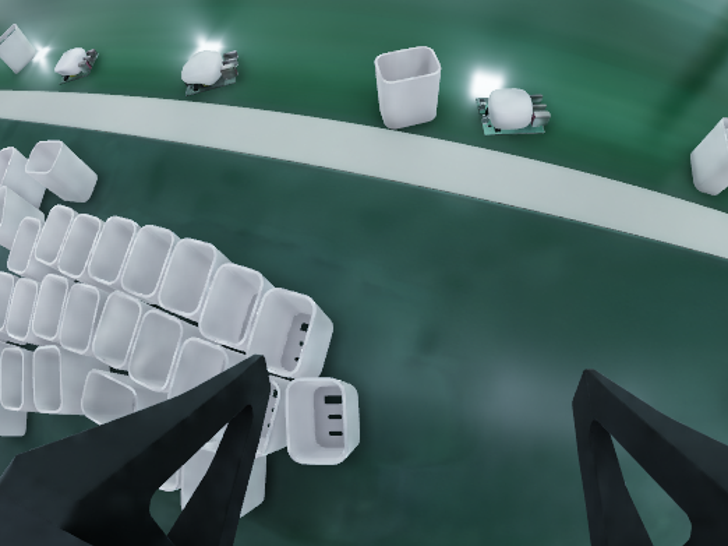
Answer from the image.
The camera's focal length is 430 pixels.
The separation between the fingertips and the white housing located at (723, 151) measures 297 millimetres.
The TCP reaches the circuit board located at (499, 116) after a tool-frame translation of 52 millimetres right, 40 millimetres up and 227 millimetres forward.
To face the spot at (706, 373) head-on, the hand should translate 201 millimetres right and 107 millimetres down.
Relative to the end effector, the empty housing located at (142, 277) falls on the left.
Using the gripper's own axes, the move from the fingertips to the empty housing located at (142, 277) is 177 millimetres left, 32 millimetres down and 106 millimetres forward.
